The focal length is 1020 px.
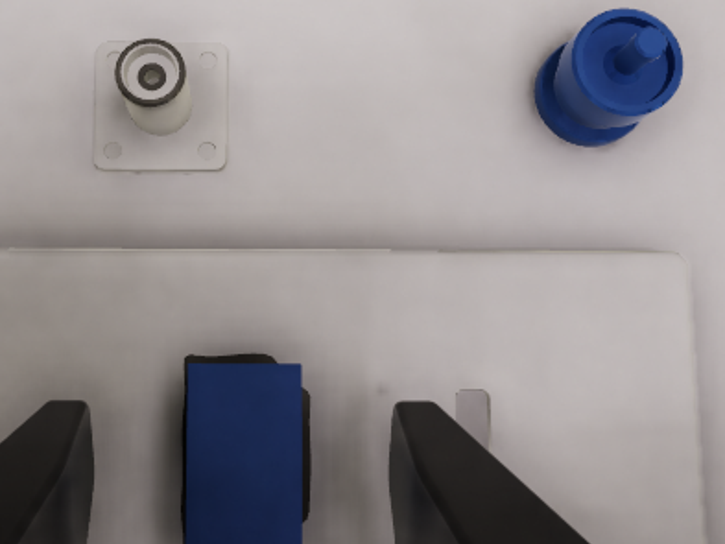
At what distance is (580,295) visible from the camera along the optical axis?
12.9 cm

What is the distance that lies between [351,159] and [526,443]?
0.04m

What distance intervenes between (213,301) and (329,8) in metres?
0.04

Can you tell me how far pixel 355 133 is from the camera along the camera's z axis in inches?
5.39

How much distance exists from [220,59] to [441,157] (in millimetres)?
32

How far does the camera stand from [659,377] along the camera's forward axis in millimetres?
129

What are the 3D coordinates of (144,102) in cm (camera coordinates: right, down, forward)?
(-2.5, -2.0, 11.8)

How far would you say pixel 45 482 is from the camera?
0.281ft

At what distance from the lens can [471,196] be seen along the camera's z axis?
5.43 inches

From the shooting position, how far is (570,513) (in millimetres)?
126

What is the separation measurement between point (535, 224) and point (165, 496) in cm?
5.9

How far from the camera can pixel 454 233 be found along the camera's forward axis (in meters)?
0.14

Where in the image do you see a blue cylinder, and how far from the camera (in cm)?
(585, 76), 12.5 cm

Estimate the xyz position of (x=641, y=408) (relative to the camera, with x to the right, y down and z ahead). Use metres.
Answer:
(0.033, 0.016, 0.129)

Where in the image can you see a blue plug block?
(246, 452)

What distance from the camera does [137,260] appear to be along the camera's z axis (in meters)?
0.12
